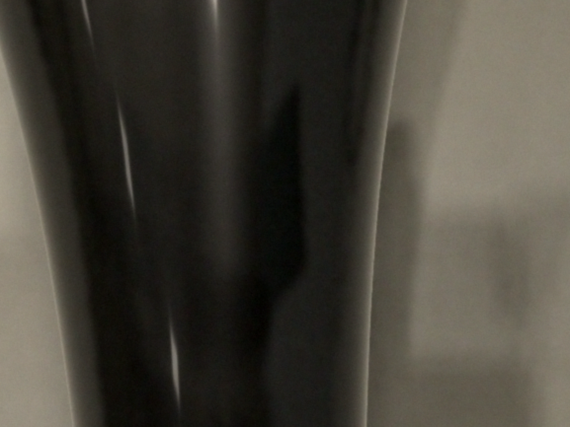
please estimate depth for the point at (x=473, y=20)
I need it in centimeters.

15.9 centimeters

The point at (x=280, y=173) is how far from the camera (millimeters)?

93 millimeters

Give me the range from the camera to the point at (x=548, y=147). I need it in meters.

0.157 meters

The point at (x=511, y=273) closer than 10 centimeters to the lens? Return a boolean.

False

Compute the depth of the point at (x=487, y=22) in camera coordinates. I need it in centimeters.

15.9 centimeters

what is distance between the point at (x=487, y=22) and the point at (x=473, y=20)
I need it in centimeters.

0.3 centimeters

